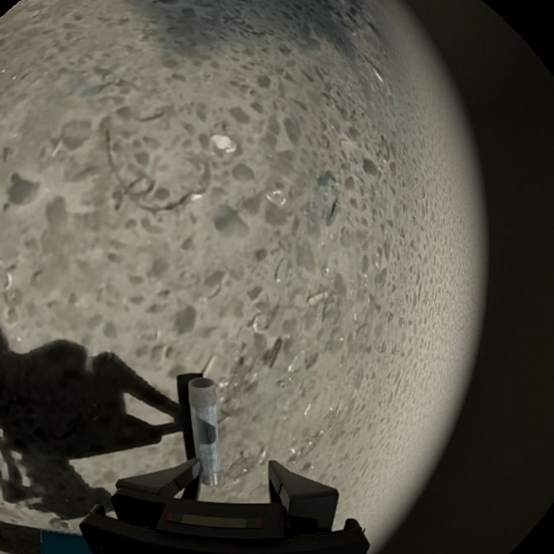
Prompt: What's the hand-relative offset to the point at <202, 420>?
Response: 0.023 meters left; 0.030 meters up; 0.016 meters forward

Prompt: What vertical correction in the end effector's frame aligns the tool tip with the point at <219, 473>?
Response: 0.030 meters down

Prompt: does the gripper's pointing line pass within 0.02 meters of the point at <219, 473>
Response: no

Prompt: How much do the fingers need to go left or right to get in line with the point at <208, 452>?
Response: 0.022 meters left

